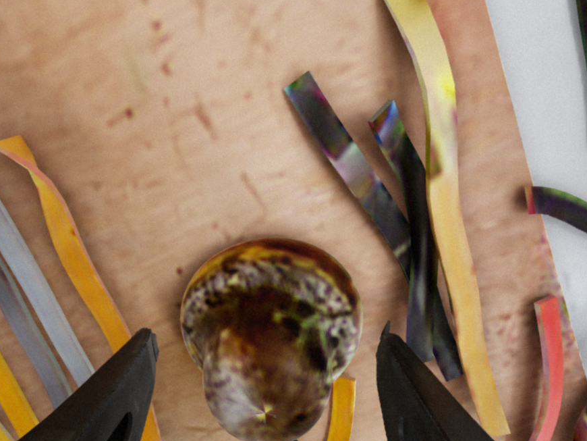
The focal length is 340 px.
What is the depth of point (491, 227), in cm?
11.4
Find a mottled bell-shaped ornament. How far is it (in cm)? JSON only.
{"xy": [276, 387], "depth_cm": 8.1}
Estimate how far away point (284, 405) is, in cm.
8.1
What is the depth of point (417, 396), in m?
0.070
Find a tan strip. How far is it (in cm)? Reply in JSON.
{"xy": [465, 312], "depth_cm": 10.9}
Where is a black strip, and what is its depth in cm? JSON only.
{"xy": [376, 208], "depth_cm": 10.6}
